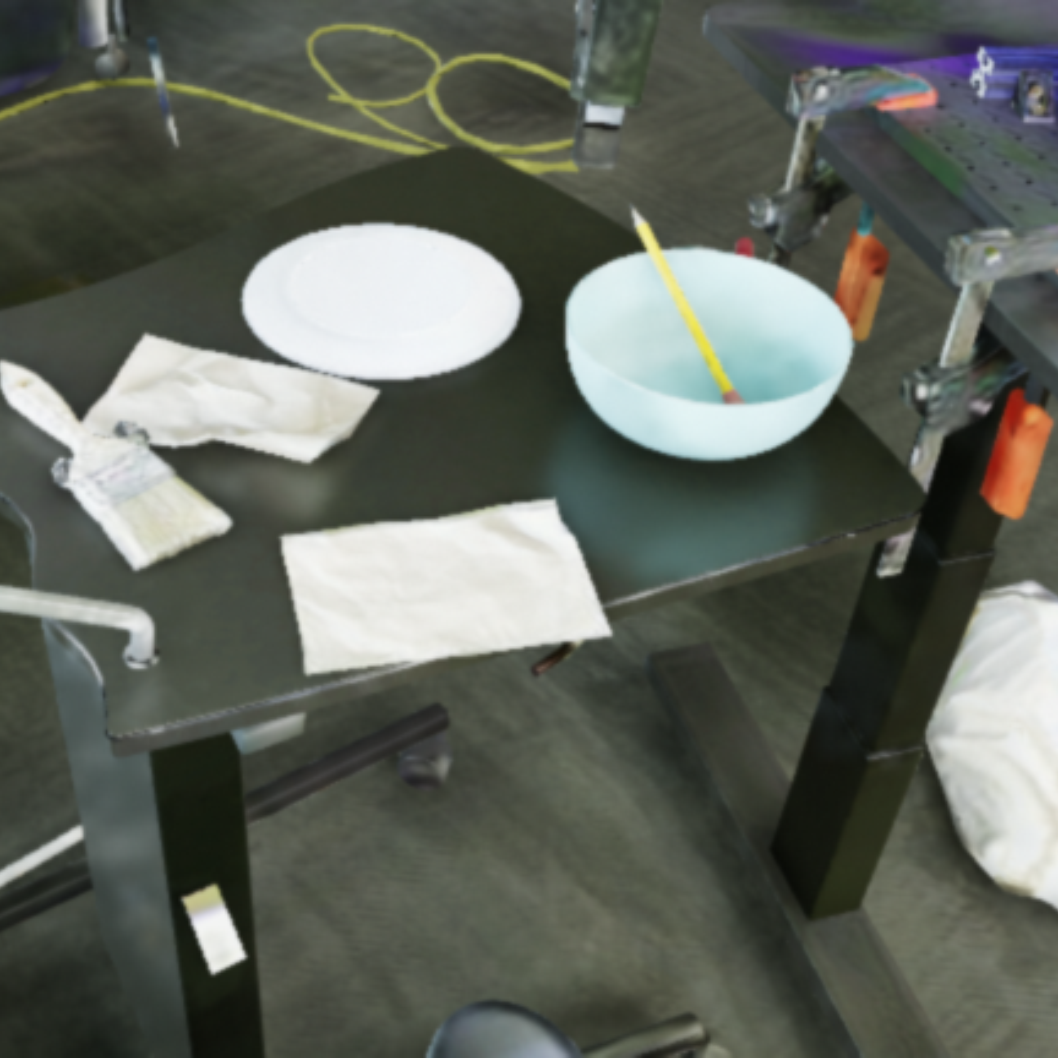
Operator: How long do you think the beige paper sheet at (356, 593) is? No need to be exact.
Robot: 16 cm.
Operator: Of the yellow pencil and the beige paper sheet, which has the smaller depth?
Robot: The beige paper sheet.
Operator: In three-dimensional space, how far apart are the crumpled beige paper at (231, 397) and the paint brush at (123, 500)? No need to be exact.
Robot: 12 cm.
